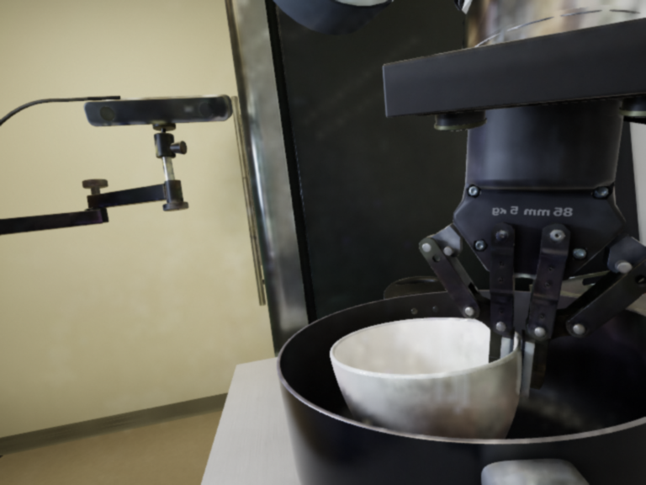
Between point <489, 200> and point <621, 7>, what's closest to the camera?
Point <621, 7> sits closer.

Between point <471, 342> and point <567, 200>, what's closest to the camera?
Point <567, 200> sits closer.

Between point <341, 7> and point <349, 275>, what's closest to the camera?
Point <341, 7> sits closer.

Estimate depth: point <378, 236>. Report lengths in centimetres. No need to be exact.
Around 63 centimetres.

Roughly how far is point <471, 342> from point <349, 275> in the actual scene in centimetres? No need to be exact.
Looks like 35 centimetres.

